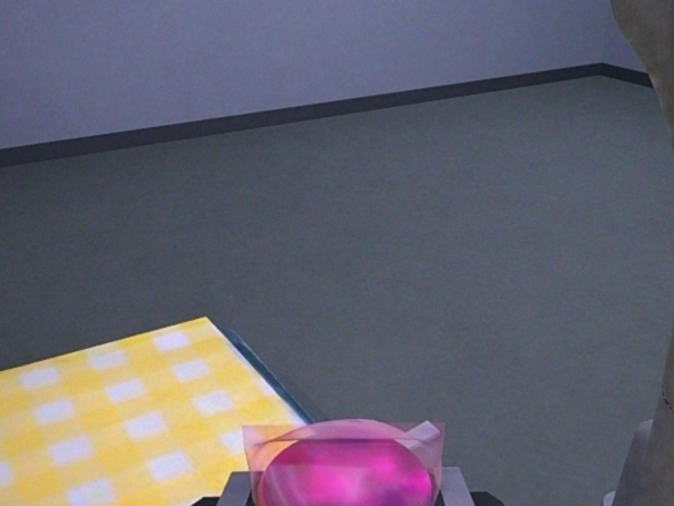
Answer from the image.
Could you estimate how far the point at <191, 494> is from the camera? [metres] 0.520 metres
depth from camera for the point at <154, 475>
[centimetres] 53.8 centimetres
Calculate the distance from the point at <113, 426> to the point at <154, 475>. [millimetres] 70 millimetres
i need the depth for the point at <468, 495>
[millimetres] 134 millimetres
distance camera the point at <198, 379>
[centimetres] 64.3 centimetres
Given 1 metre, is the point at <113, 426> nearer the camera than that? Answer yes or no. Yes
